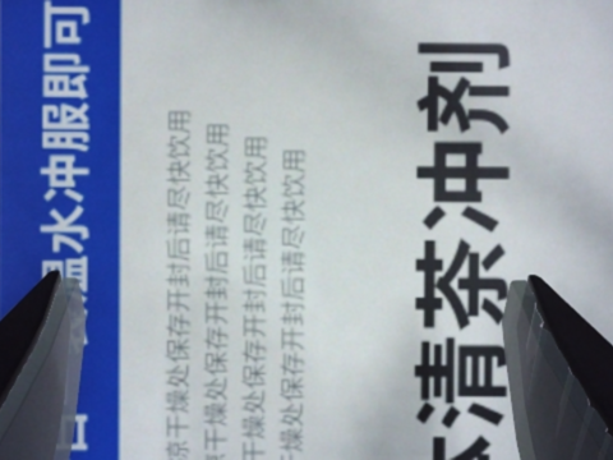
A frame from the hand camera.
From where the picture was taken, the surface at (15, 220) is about 5.6 inches away.
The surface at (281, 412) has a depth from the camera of 5.6 inches.
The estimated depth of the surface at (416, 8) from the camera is 5.6 inches.
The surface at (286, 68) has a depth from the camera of 5.6 inches.
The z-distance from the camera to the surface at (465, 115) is 5.6 inches.
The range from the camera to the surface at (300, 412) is 5.6 inches.
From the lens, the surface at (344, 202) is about 5.6 inches away.
